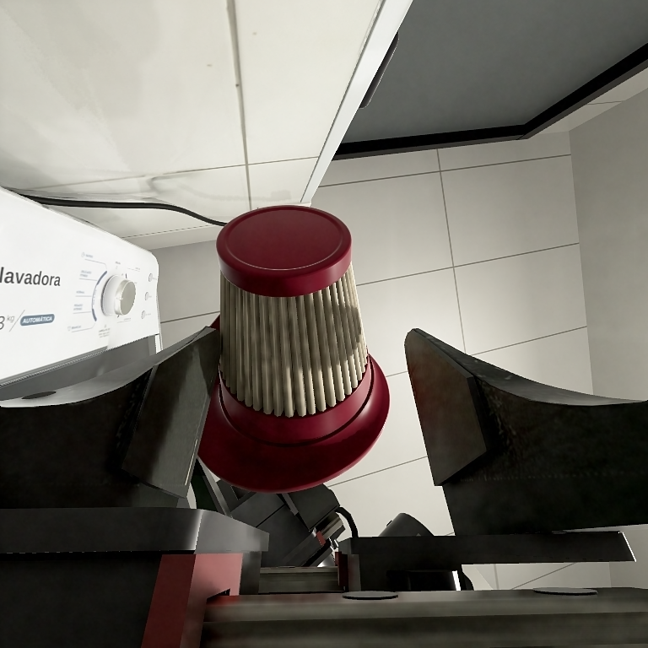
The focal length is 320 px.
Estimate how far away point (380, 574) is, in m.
0.064
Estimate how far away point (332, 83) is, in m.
0.310
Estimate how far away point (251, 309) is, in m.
0.113
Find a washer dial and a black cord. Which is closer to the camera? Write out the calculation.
Washer dial: at (115, 296), depth ≈ 44.7 cm
Black cord: at (177, 208), depth ≈ 51.5 cm
Depths: 44.7 < 51.5
Closer: washer dial
